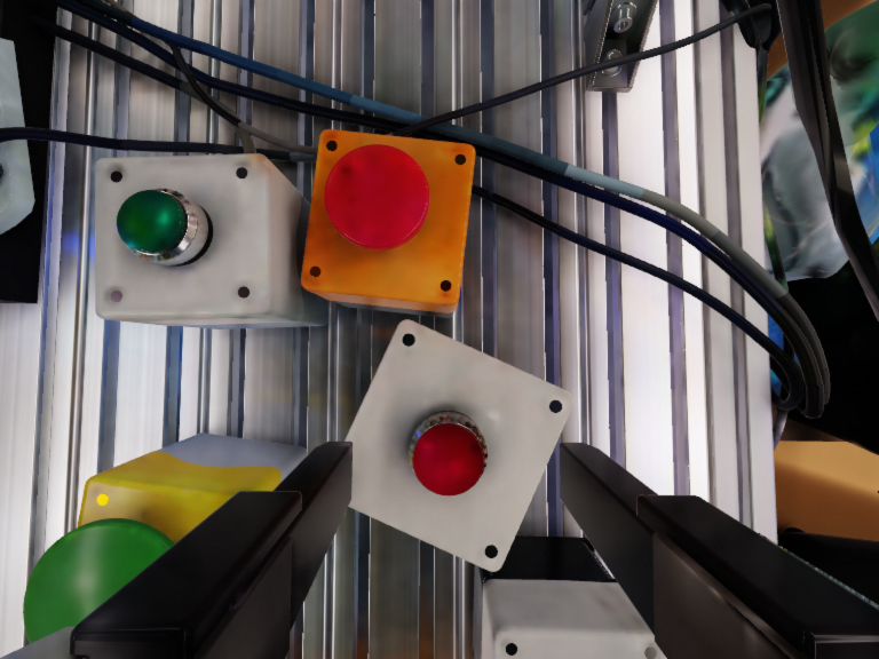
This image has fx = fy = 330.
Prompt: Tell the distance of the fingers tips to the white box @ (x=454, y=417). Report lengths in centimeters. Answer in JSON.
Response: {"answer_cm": 2.4}

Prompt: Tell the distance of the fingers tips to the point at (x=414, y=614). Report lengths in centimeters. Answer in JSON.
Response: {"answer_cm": 17.5}

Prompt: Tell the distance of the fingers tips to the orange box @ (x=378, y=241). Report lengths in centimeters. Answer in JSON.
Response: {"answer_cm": 8.3}

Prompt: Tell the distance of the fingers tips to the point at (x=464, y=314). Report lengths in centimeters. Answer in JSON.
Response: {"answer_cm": 12.9}

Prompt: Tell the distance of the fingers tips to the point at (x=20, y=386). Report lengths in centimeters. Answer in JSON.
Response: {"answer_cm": 29.1}

